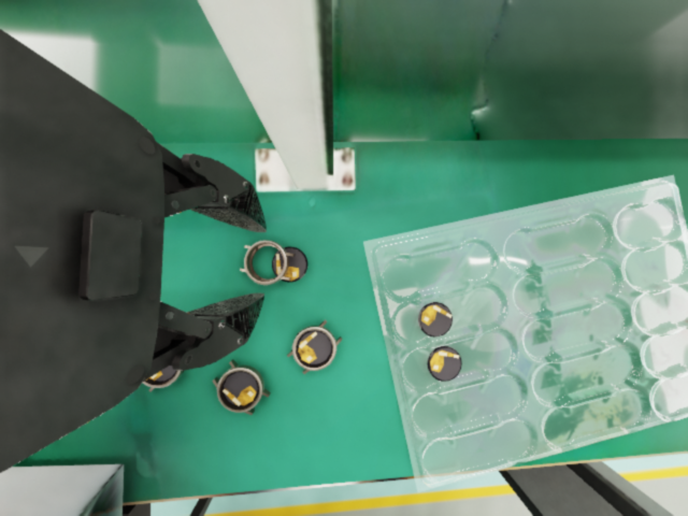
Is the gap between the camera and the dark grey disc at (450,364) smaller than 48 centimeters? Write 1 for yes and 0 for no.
1
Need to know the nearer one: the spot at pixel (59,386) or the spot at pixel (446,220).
The spot at pixel (59,386)
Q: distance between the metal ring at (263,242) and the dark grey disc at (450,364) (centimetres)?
About 23.0 centimeters
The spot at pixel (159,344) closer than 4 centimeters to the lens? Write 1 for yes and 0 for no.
0
